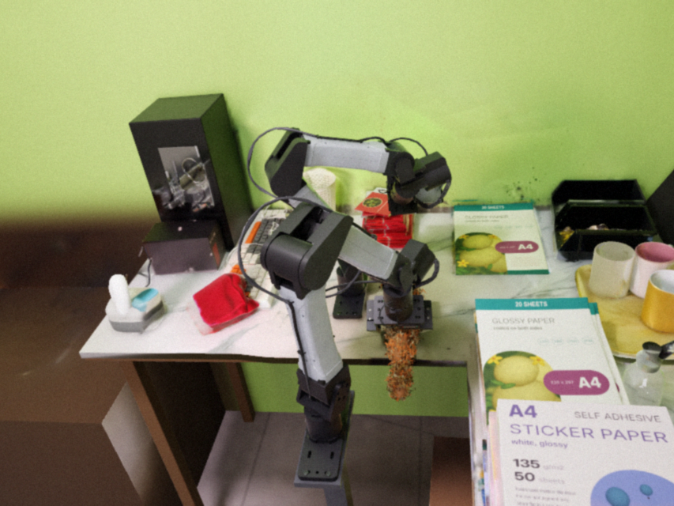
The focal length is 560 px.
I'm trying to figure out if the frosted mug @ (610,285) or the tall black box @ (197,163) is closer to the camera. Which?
frosted mug
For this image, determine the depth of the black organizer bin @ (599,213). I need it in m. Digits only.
1.41
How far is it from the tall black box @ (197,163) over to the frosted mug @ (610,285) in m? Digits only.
1.02
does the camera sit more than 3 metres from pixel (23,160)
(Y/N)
N
